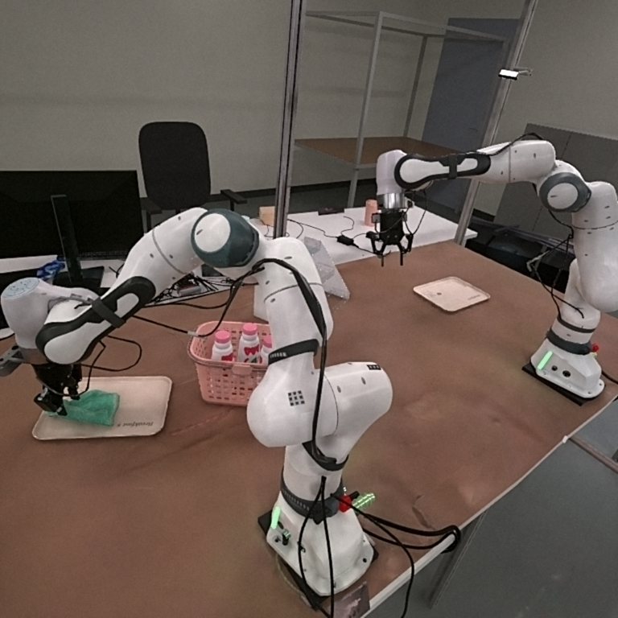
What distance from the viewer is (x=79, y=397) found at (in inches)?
41.90

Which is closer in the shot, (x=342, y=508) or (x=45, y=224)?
(x=342, y=508)

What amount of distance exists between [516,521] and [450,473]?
3.253 feet

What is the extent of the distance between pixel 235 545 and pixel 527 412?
930 millimetres

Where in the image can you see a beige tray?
(142, 418)

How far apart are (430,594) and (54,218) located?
188.2 cm

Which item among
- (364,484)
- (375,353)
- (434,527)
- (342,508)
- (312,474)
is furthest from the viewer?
(375,353)

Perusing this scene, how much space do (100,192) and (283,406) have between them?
132.1 cm

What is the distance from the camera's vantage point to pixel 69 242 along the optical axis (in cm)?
154.8

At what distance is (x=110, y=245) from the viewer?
1675mm

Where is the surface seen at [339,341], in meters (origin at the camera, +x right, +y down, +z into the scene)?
(0.110, 0.116, 1.485)

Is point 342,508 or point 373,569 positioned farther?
point 373,569

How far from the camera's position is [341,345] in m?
1.47

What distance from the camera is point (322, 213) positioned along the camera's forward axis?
2.63 metres

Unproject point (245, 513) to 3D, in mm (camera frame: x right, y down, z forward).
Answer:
(-137, 444, 905)

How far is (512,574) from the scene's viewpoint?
1.56 m

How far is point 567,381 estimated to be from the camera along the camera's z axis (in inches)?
53.45

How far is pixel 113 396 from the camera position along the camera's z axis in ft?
3.70
